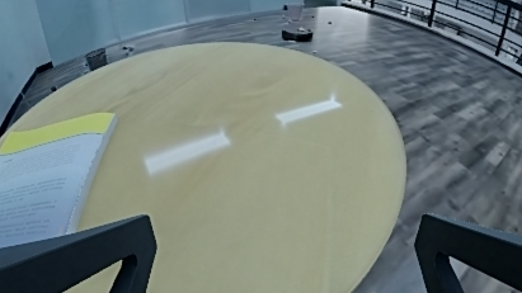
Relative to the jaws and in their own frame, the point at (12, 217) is 24.6 cm left, 5.3 cm down and 6.4 cm forward.
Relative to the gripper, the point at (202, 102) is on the left.
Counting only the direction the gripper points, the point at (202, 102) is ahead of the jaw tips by 27.1 cm.
